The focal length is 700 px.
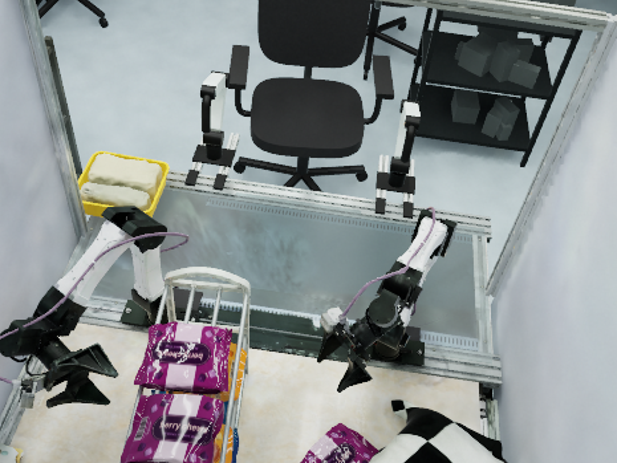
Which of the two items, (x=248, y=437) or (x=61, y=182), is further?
(x=61, y=182)

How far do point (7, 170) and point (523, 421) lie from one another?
130.6cm

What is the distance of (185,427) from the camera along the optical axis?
125.3 centimetres

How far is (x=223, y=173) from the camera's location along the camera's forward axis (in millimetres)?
2283

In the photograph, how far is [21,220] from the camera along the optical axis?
167.4 centimetres

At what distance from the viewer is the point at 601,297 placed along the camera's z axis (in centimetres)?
126.7

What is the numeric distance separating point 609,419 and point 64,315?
1.06 meters

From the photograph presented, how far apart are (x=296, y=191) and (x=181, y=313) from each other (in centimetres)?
58.9

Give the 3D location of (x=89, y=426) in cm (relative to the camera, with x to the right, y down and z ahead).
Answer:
(-51.9, 46.2, 167.7)

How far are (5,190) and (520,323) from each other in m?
1.27

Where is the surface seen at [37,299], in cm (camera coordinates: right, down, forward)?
(-70.8, 17.7, 184.8)

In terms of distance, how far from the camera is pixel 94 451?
163.8cm

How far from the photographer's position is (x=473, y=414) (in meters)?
1.77

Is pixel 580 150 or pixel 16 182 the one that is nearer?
pixel 580 150

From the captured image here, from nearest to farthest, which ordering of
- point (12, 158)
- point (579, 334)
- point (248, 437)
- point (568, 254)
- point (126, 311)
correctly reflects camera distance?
1. point (579, 334)
2. point (568, 254)
3. point (12, 158)
4. point (248, 437)
5. point (126, 311)

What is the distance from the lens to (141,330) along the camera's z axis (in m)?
1.86

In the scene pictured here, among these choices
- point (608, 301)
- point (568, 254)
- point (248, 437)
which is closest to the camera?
point (608, 301)

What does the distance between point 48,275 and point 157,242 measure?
47.9 cm

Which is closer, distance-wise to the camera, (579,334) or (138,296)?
(579,334)

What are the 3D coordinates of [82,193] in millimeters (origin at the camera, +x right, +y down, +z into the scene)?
(-657, -113, 2050)

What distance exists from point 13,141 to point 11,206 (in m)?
0.15

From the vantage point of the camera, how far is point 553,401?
1441 mm

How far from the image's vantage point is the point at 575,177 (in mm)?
1497
